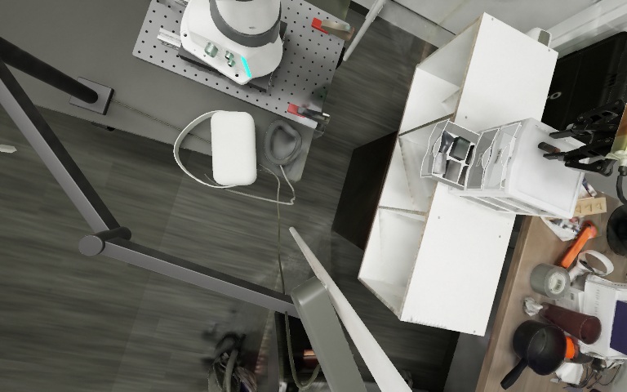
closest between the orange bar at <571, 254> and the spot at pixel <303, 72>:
the spot at pixel <303, 72>
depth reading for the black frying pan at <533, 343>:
0.862 metres
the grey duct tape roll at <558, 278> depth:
0.839 metres
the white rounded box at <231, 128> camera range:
0.535 metres
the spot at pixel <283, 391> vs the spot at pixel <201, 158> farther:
the spot at pixel <201, 158>
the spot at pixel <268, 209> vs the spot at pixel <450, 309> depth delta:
0.712 metres
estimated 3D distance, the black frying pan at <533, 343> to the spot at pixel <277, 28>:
1.279 metres
